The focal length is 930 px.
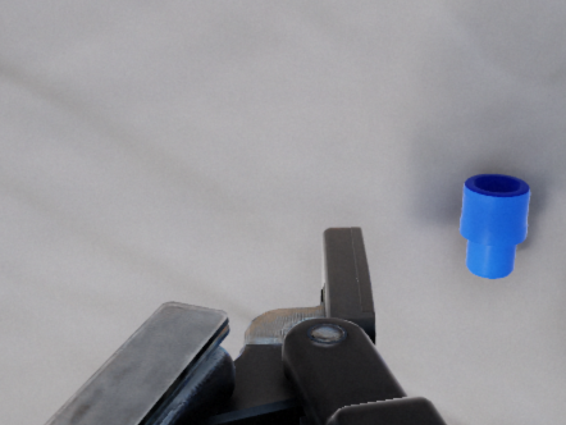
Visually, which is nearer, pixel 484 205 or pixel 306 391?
pixel 306 391

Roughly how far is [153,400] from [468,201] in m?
0.099

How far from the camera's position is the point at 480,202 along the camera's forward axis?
0.183m

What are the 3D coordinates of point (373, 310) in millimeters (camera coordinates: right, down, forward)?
(13, 14, 135)

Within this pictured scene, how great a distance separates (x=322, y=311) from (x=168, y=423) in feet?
0.128

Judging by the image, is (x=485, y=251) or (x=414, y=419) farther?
(x=485, y=251)

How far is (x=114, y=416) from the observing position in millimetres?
102

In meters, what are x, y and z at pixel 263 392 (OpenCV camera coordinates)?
(-0.003, 0.023, 0.122)

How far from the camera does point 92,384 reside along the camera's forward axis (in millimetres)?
107

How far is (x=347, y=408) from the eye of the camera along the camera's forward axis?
10.2cm

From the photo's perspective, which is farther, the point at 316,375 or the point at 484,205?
the point at 484,205

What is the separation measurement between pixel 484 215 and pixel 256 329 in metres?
0.066

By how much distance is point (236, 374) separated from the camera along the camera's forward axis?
126 millimetres

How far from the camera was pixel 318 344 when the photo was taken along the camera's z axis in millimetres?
122

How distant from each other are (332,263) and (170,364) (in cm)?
4.6

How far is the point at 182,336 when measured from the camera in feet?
0.383

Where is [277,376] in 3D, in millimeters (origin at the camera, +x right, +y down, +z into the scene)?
(-1, 22, 125)

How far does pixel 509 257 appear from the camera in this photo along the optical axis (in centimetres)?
18.8

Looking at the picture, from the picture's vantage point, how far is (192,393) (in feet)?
0.369

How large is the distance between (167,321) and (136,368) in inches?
0.43
